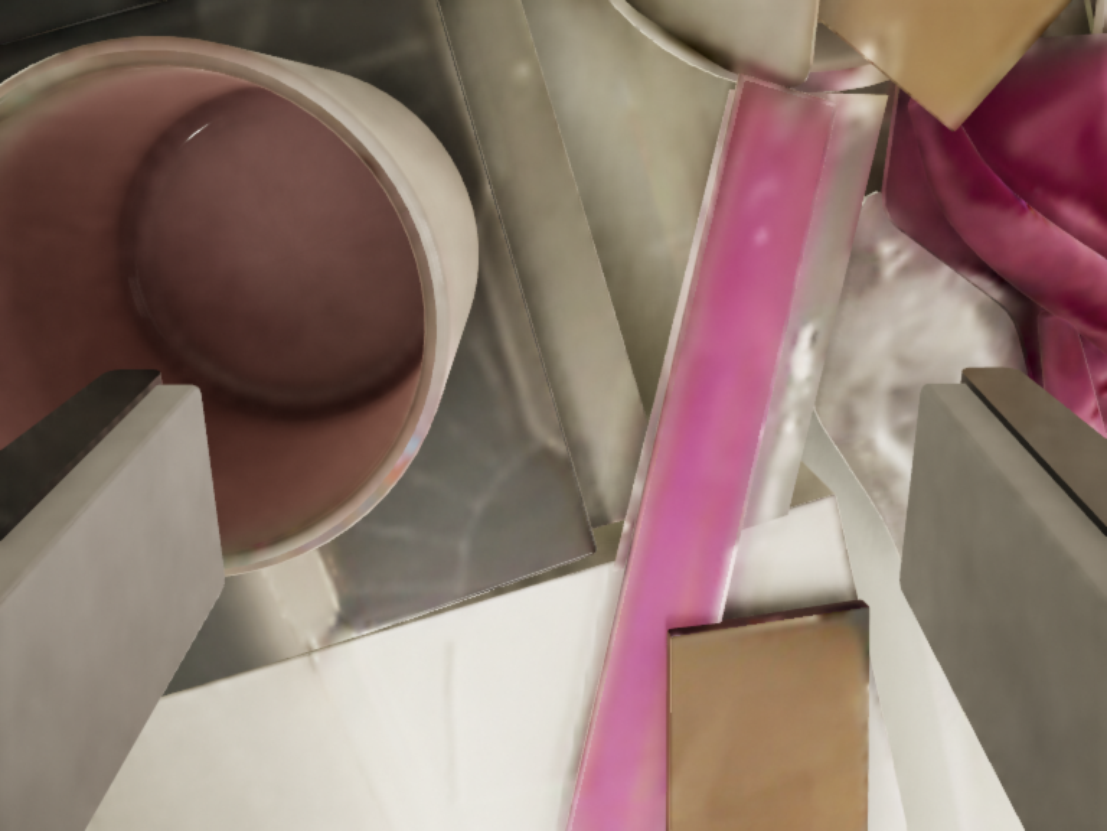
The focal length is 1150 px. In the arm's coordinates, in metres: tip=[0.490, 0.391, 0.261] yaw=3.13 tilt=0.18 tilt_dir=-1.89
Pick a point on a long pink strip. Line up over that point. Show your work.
Long pink strip: at (692, 445)
Going straight down, the gripper lands at: (529, 277)
Gap right in the image ≈ 0.036 m
Gap up in the image ≈ -0.037 m
Image right, in the arm's axes = (cos(yaw), sin(yaw)) = (cos(3.13), sin(3.13)) = (-1.000, 0.012)
Image up, in the arm's axes = (-sin(yaw), cos(yaw)) = (-0.012, -1.000)
Move = gap right × image right + gap up × image up = 0.036 × (-1.000, 0.012) + (-0.037) × (-0.012, -1.000) = (-0.036, 0.037) m
New position = tip + move = (0.490, 0.391) + (-0.036, 0.037) = (0.454, 0.428) m
Length of the move = √((-0.036)² + 0.037²) = 0.052 m
Already lined up (within 0.02 m)? 0.052 ≥ 0.02, so no
